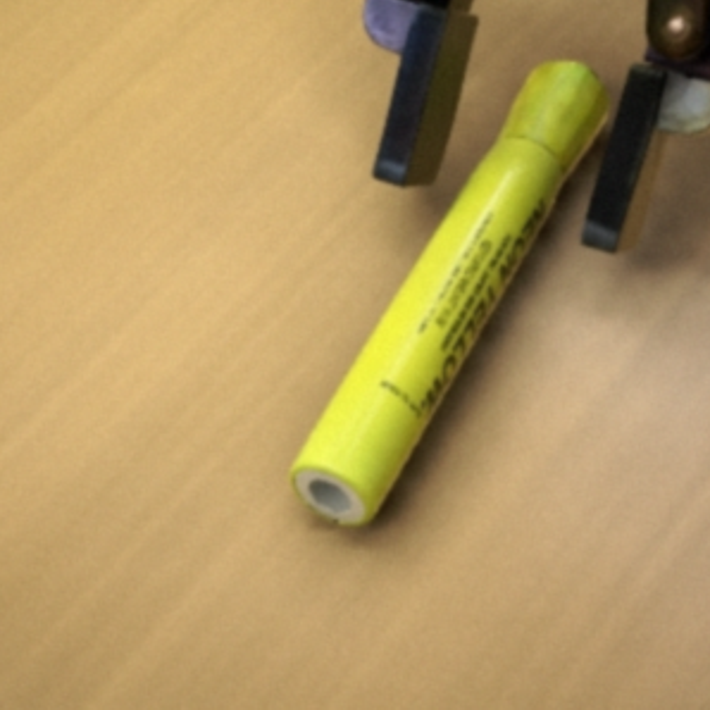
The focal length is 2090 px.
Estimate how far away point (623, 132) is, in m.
0.401
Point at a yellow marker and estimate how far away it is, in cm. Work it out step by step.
Location: (406, 337)
Opposite edges: (388, 305), (466, 352)
Size in the image = sqrt((466 - 388)**2 + (352 - 305)**2) = 91 px
Actual size ~ 1.7 cm
Depth = focal length * actual size / size in the image = 2090 * 1.7 / 91 = 39.0 cm
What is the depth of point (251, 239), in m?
0.434
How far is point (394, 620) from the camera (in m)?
0.372
